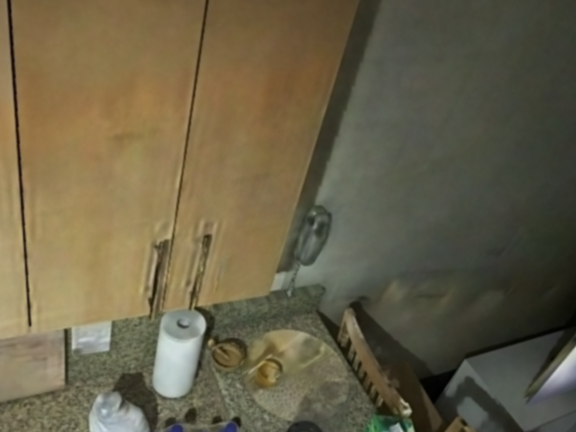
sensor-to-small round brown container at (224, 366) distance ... 6 feet
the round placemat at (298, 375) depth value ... 6 feet
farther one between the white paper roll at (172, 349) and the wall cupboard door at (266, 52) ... The white paper roll
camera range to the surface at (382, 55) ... 5 feet
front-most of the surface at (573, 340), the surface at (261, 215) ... The surface at (261, 215)
